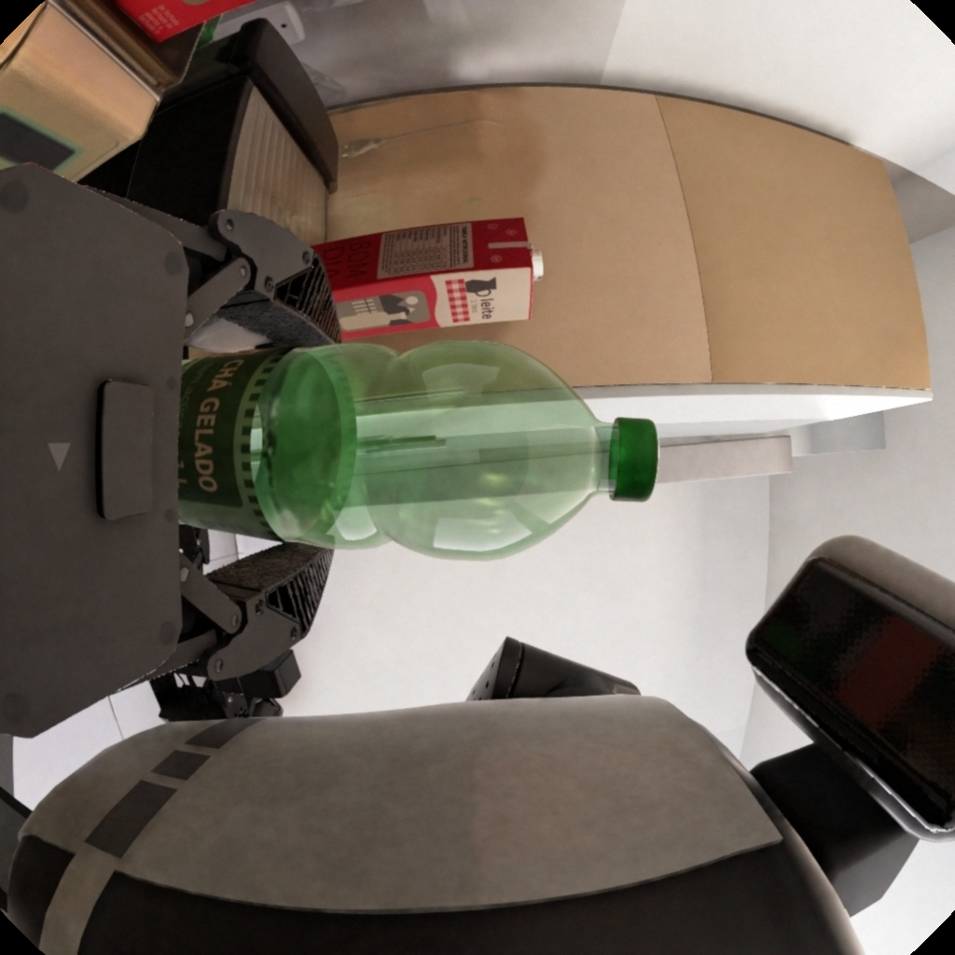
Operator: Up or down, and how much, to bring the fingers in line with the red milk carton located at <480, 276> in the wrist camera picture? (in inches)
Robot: About 5.4 inches up.
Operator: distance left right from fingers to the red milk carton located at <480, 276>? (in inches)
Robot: Estimate: 1.8 inches right.
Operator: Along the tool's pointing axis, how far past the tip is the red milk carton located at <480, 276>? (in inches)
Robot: I'd say 5.9 inches.
